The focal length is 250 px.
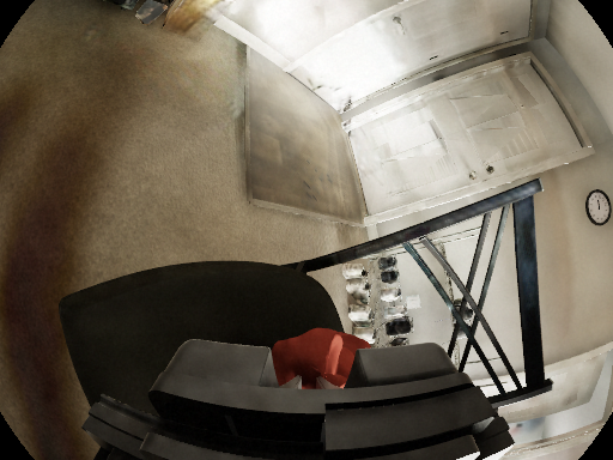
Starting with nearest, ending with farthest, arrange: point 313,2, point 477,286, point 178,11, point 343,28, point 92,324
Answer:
1. point 92,324
2. point 178,11
3. point 313,2
4. point 343,28
5. point 477,286

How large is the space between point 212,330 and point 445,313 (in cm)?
178.9

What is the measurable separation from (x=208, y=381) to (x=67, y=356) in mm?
701

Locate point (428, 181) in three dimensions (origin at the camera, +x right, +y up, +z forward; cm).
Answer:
(96.4, 38.5, 175.9)

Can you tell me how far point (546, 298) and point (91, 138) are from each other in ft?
8.219

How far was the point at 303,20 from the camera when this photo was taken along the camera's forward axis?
1.193 m

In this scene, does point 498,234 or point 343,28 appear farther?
point 343,28

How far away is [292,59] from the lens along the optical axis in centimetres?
153.2

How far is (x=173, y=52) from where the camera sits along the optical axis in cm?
80.6

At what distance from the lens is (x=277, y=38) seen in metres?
1.315

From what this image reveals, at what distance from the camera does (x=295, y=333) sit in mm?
350

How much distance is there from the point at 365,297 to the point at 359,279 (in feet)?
0.474

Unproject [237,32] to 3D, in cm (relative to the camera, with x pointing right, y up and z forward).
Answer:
(-44.3, 126.8, 118.1)

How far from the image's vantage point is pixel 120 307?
17.8cm

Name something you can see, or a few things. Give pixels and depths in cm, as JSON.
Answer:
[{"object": "black chair", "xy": [186, 301], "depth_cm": 23.8}, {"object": "white shoe", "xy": [362, 291], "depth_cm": 144.9}, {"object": "black shoe", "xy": [400, 328], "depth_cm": 140.6}, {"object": "tennis shoe", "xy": [365, 318], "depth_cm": 136.8}]

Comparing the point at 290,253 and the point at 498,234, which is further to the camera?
the point at 290,253

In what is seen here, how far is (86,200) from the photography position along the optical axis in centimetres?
48.2

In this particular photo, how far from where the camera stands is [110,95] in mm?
563
